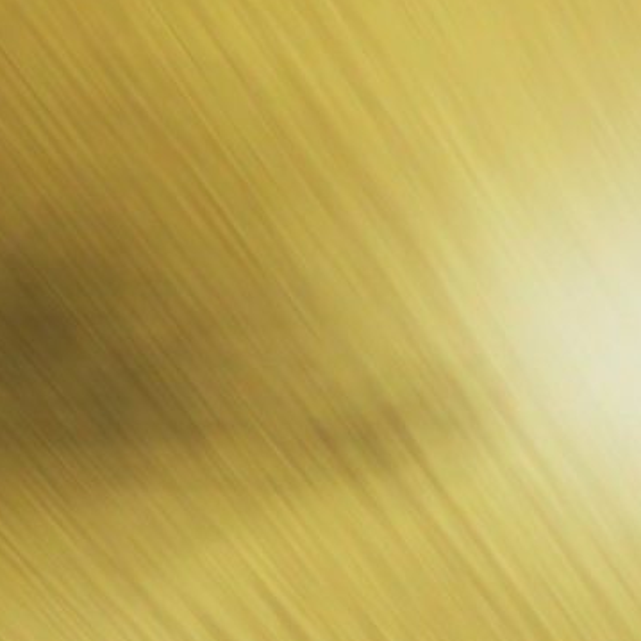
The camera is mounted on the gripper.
<question>How far back from the lens is the point at (234, 231)? Report lengths in cm. Use a full sentence.</question>
<answer>The z-distance from the camera to the point at (234, 231) is 14.2 cm.</answer>
<question>Give me the range from the camera to the point at (495, 604). Report lengths in cm. Use a full sentence.</question>
<answer>Looking through the camera, the point at (495, 604) is about 15.1 cm away.</answer>
<question>Work out how far the point at (625, 461) is from the camera's viewpoint. Report lengths in cm. Use a full sentence.</question>
<answer>Relative to the camera, the point at (625, 461) sits at a depth of 14.5 cm.</answer>
<question>Tell me how far it is between the point at (113, 225) and the point at (582, 25). Report lengths in cm. Use a full sentence.</question>
<answer>Going straight from the point at (113, 225) to the point at (582, 25) covers 8.3 cm.</answer>
<question>From the point at (234, 231), how far is the point at (625, 461)? Report lengths in cm. Use a full sentence.</question>
<answer>The distance separating the point at (234, 231) and the point at (625, 461) is roughly 8.1 cm.</answer>
<question>What's the distance from my viewpoint to the point at (86, 632)? Report lengths in cm. Use a full sentence.</question>
<answer>The camera's distance to the point at (86, 632) comes out to 15.6 cm.</answer>
<question>What's the distance to the point at (113, 225) from the camera position? Report lengths in cm. Use a full sentence.</question>
<answer>Seen from the camera, the point at (113, 225) lies at a depth of 14.3 cm.</answer>
<question>Estimate the distance between the camera and the point at (582, 25). Report lengths in cm. Use a full sentence.</question>
<answer>The z-distance from the camera to the point at (582, 25) is 13.3 cm.</answer>
